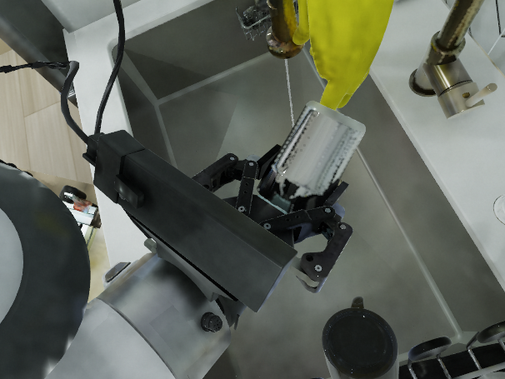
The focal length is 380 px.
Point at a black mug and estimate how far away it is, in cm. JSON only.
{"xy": [376, 356], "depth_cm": 33.5}
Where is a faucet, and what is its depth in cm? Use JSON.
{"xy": [442, 65], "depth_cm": 49.1}
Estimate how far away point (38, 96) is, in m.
2.02
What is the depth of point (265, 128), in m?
0.87
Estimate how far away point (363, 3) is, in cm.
41.1
